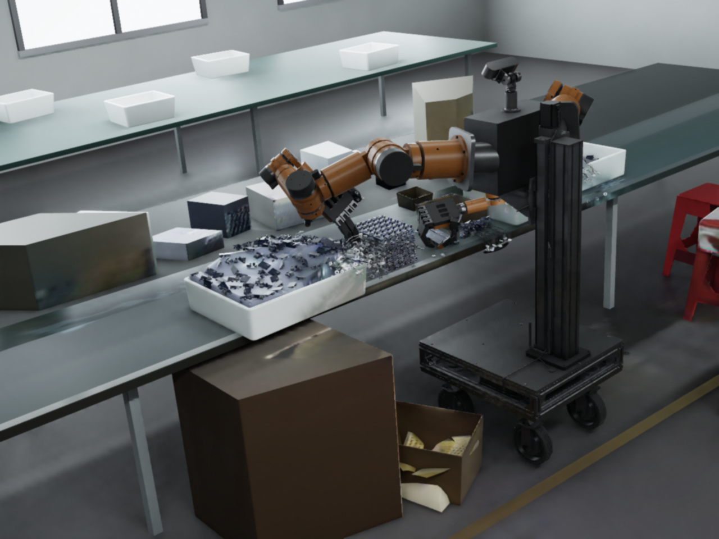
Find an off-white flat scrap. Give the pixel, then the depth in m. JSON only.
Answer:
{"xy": [437, 501], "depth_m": 3.491}

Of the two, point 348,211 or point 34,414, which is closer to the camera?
point 34,414

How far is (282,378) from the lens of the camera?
3.136 metres

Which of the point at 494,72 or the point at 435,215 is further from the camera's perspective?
the point at 435,215

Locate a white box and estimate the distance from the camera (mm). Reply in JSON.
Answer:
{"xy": [298, 302], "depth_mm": 3285}

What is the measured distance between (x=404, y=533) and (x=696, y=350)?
1853 mm

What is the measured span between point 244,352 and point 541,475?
4.067 feet

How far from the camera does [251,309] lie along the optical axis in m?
3.160

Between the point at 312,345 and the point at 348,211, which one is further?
the point at 348,211

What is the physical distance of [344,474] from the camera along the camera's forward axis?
130.17 inches

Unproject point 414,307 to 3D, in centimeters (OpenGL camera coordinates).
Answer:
(29.0, -20.4, -511.9)

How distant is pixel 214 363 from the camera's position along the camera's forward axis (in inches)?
128.65

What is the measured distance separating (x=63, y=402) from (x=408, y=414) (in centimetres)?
140.0

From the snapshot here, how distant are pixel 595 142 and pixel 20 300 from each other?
3030 mm

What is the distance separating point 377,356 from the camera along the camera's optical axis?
10.609 feet

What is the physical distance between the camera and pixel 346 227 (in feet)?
11.918

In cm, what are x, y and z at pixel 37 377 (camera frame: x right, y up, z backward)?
(-102.6, -34.3, -308.1)

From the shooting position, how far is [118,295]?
11.984 feet

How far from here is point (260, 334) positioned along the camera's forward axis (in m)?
3.218
